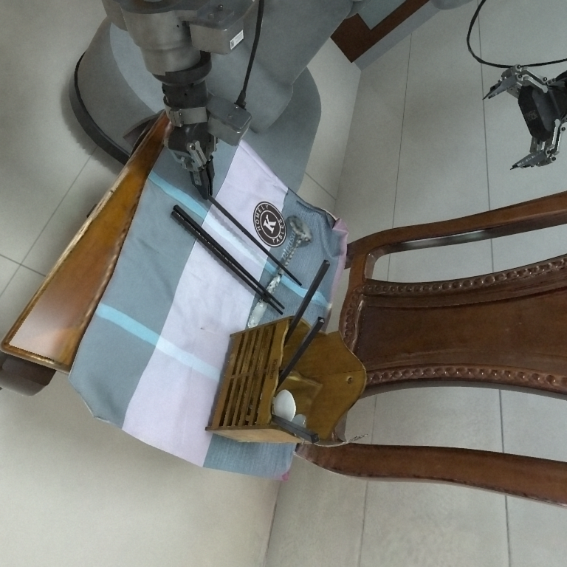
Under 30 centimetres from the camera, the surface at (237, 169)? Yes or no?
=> No
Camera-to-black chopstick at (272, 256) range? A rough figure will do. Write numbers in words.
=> Sixty-five centimetres
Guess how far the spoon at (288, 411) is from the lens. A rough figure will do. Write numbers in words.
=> Forty-three centimetres
